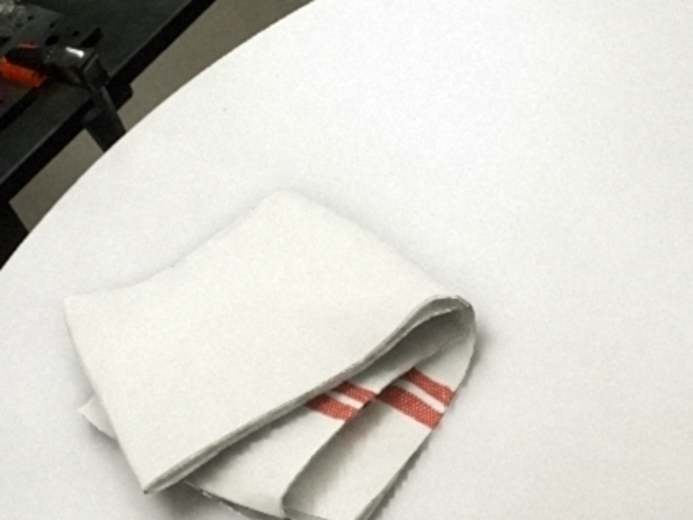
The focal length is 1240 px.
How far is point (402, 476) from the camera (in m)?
0.58
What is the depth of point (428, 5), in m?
0.82
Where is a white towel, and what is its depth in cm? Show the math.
Location: (295, 350)
Opposite edges: (164, 488), (348, 218)
Apparent size = √((348 − 164)² + (488 − 218)²) = 327 px
Physical size ≈ 17.3 cm
Depth = focal length × physical size / apparent size = 1240 × 17.3 / 327 = 65.6 cm
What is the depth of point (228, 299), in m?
0.65
